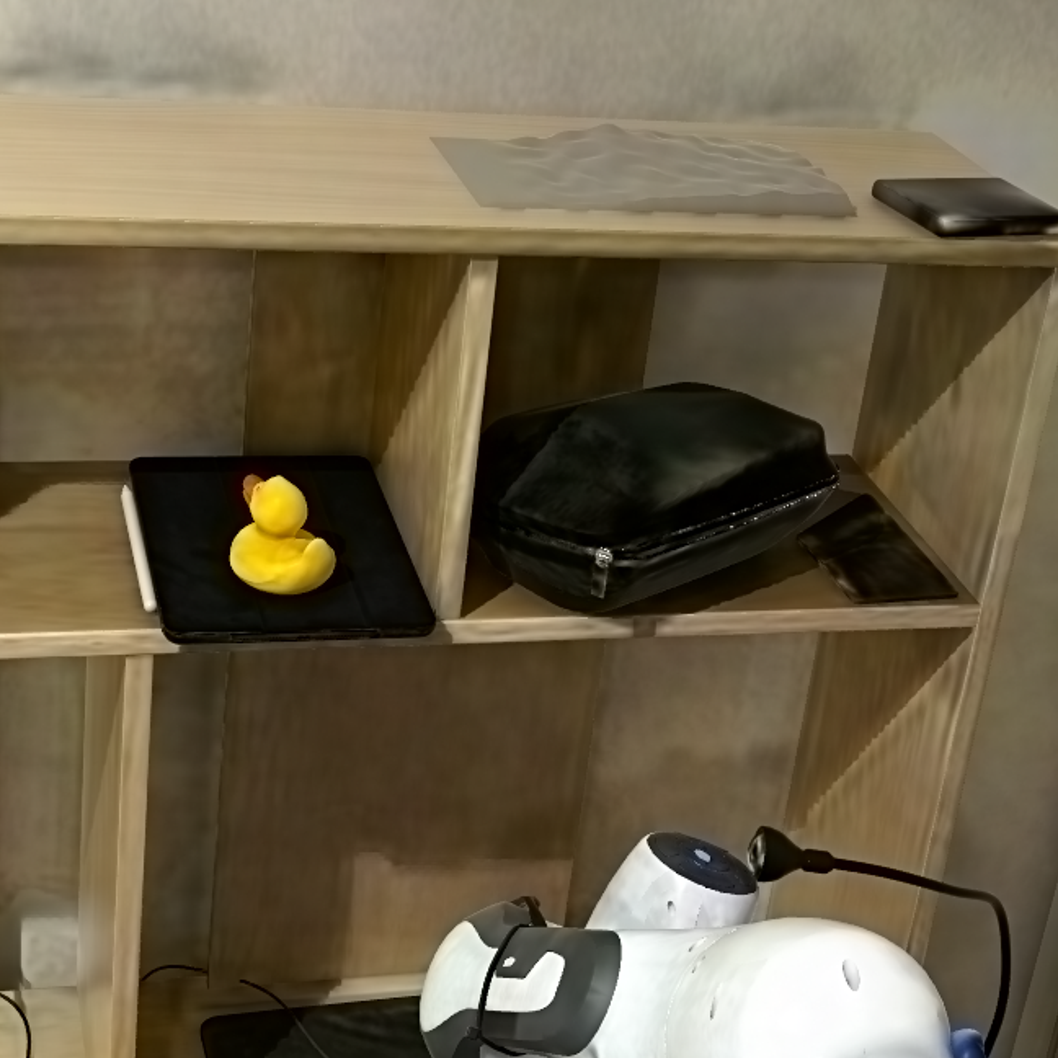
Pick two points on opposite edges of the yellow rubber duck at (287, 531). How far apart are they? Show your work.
Real size ~ 7.1 cm
Edges: (275, 594), (296, 486)
Apparent size = sqrt((296 - 275)**2 + (594 - 486)**2) = 110 px
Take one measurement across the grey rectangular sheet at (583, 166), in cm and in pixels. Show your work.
Real size ~ 25.0 cm
Edges: (449, 163), (824, 173)
Apparent size = sqrt((824 - 449)**2 + (173 - 163)**2) = 375 px
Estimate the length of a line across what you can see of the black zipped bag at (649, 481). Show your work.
Real size ~ 14.3 cm
Edges: (630, 392), (673, 587)
Apparent size = sqrt((673 - 630)**2 + (587 - 392)**2) = 200 px
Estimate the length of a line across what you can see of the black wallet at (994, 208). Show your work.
Real size ~ 11.1 cm
Edges: (891, 208), (1056, 208)
Apparent size = 1056 - 891 = 165 px
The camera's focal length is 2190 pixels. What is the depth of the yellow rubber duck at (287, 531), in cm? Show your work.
Depth = focal length * real size / apparent size = 2190 * 7.1 / 110 = 141.4 cm
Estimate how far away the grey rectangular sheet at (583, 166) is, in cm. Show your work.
Depth = focal length * real size / apparent size = 2190 * 25.0 / 375 = 146.0 cm
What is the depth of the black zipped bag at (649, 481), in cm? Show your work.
Depth = focal length * real size / apparent size = 2190 * 14.3 / 200 = 156.6 cm
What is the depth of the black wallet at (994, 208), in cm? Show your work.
Depth = focal length * real size / apparent size = 2190 * 11.1 / 165 = 147.3 cm
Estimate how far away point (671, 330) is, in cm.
171.7
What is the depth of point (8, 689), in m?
1.700
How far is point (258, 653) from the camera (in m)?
1.676
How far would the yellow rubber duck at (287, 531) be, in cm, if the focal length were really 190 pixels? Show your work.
Depth = focal length * real size / apparent size = 190 * 7.1 / 110 = 12.3 cm
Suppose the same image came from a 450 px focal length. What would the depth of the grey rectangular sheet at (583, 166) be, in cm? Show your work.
Depth = focal length * real size / apparent size = 450 * 25.0 / 375 = 30.0 cm
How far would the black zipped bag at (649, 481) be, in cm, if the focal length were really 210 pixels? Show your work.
Depth = focal length * real size / apparent size = 210 * 14.3 / 200 = 15.0 cm
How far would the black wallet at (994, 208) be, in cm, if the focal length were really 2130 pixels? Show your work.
Depth = focal length * real size / apparent size = 2130 * 11.1 / 165 = 143.3 cm
